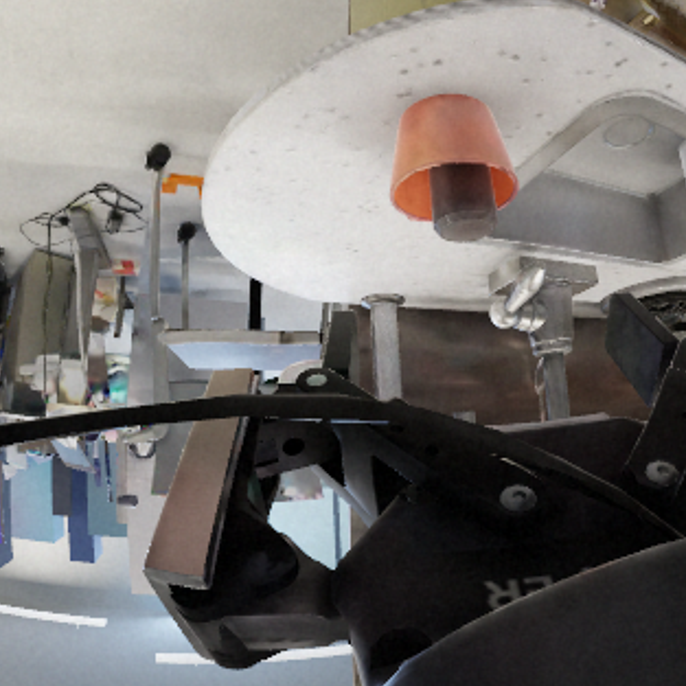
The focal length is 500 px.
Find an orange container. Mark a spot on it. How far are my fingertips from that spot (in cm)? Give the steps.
Where the fingertips would meet: at (480, 306), depth ≈ 17.0 cm
Orange container: at (419, 147), depth ≈ 19.9 cm
Forward = object depth − fingertip depth = 19.9 − 17.0 = 2.9 cm
Right of the fingertips ≈ -1.9 cm
Down from the fingertips ≈ -6.2 cm
Straight-line distance = √(forward² + right² + down²) = √(2.9² + (-1.9)² + (-6.2)²) = 7.1 cm
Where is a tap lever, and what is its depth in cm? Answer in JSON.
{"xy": [516, 316], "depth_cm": 40.0}
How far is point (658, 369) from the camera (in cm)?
12.4
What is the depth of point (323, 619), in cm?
6.3
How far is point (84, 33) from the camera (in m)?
0.742
